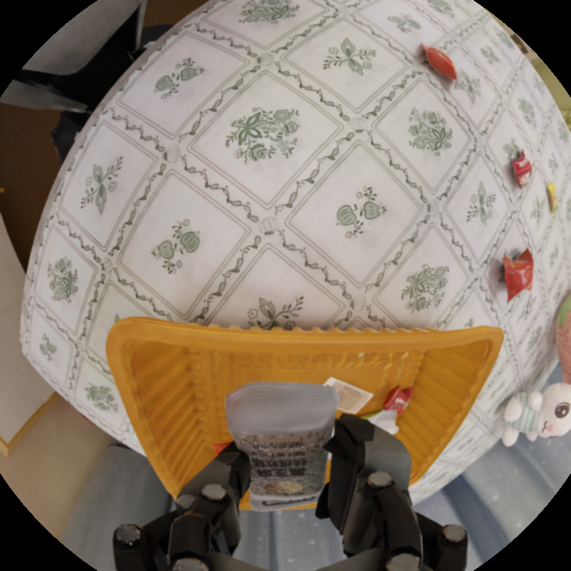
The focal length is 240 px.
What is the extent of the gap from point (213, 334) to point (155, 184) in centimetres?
11.6

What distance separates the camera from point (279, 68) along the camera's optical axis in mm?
120

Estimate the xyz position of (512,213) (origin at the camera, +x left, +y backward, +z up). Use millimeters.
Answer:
(-247, -162, 79)

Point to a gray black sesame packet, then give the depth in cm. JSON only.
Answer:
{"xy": [275, 428], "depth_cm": 8.2}

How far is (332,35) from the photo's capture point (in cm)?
11.0

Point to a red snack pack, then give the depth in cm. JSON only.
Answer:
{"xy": [512, 269], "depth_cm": 15.6}

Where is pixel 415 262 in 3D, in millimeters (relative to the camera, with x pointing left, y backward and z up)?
(-105, -169, 19)

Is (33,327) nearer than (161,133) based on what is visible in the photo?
No

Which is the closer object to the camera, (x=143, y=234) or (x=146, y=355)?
(x=146, y=355)

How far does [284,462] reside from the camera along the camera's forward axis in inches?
3.23

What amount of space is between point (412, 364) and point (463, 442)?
0.933ft

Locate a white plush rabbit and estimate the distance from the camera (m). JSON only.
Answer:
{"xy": [517, 415], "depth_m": 0.205}

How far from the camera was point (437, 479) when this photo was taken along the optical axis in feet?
1.01

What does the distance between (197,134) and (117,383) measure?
16.8 centimetres

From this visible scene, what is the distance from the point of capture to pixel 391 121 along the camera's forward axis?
13.7 cm

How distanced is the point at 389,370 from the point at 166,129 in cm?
27.1

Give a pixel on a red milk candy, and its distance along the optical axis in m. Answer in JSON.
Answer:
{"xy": [525, 172], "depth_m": 0.135}

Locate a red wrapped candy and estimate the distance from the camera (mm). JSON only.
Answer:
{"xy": [444, 72], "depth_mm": 111}

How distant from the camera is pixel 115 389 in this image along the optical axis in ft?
0.60

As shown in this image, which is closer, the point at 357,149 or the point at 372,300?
the point at 357,149

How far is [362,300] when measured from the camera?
173 mm

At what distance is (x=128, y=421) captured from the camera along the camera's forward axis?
0.20 metres
